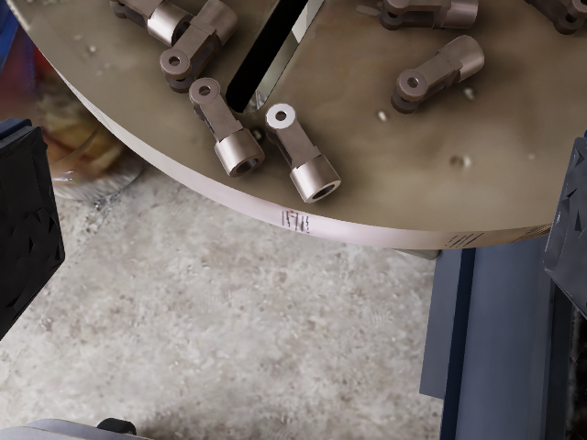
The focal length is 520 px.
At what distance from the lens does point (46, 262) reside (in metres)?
0.087

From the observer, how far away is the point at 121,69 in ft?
0.616

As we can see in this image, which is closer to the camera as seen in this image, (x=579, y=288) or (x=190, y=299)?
(x=579, y=288)

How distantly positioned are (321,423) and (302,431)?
3.9 centimetres

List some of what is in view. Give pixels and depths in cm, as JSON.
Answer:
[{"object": "metal fitting", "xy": [207, 109], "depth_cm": 17.0}]

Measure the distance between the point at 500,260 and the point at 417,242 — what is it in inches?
12.05

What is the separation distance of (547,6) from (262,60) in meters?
0.109

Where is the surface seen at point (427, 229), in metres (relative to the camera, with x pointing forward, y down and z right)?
(0.174, 0.003, 0.045)

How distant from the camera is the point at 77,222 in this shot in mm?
1059

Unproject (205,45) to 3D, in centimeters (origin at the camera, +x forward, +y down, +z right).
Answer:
(18.0, -6.0, -3.0)

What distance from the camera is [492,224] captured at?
0.574 ft

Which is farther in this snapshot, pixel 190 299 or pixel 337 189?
pixel 190 299

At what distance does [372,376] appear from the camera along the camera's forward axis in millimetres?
991

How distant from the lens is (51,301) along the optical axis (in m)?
1.018

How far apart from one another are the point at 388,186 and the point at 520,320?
274 millimetres

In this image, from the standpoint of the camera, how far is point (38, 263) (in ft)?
0.279

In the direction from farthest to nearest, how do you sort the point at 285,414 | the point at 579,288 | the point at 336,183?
the point at 285,414
the point at 336,183
the point at 579,288

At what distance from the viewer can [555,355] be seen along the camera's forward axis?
32.0 centimetres
